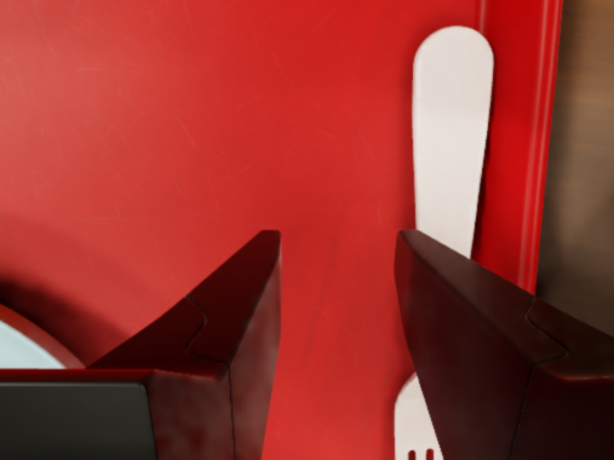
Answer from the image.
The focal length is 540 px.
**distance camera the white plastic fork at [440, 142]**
~15.4 centimetres

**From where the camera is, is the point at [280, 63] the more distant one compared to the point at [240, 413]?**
Yes

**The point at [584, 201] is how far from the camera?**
~17.2 centimetres

